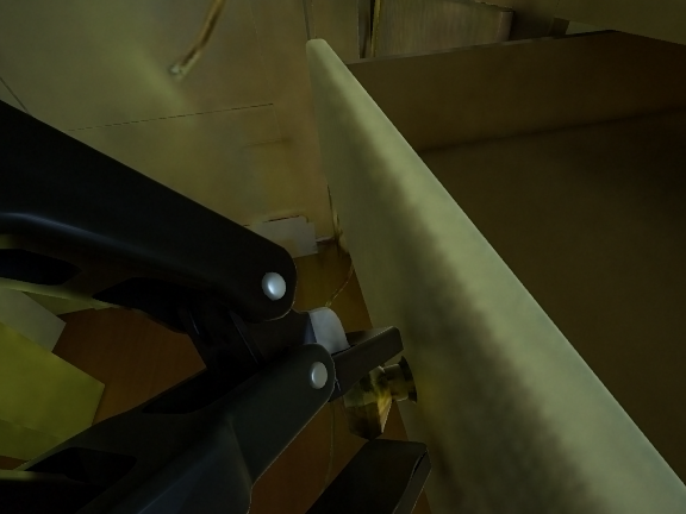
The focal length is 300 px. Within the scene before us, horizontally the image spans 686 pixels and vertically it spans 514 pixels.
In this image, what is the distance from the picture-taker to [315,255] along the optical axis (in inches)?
48.76

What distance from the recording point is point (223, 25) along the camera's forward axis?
0.683 m

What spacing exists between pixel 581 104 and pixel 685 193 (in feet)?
0.422

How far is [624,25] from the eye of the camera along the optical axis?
7.51 inches

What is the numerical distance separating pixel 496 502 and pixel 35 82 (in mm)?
1055

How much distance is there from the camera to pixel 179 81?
742mm

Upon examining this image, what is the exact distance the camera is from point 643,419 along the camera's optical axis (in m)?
0.117

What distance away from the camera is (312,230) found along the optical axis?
114.3cm

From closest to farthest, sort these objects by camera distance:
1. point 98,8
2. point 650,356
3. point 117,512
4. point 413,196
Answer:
point 117,512, point 413,196, point 650,356, point 98,8

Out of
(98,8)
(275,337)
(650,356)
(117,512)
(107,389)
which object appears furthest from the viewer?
(107,389)

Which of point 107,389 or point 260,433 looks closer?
point 260,433

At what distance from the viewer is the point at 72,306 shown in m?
1.119

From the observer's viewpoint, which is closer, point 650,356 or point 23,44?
point 650,356

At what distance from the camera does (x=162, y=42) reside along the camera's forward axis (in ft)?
2.250

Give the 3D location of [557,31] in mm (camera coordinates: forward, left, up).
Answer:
(248, -187, 195)

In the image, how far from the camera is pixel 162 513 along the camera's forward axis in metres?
0.028

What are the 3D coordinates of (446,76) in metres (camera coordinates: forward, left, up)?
(0.243, -0.087, 0.151)

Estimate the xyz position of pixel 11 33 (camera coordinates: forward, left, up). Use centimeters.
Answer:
(63.7, 67.1, 45.4)

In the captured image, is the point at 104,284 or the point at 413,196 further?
the point at 413,196

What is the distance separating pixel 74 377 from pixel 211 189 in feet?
2.066

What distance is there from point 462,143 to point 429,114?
0.170 ft

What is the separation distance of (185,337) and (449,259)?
3.724ft

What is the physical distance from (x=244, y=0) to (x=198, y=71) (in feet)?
0.629
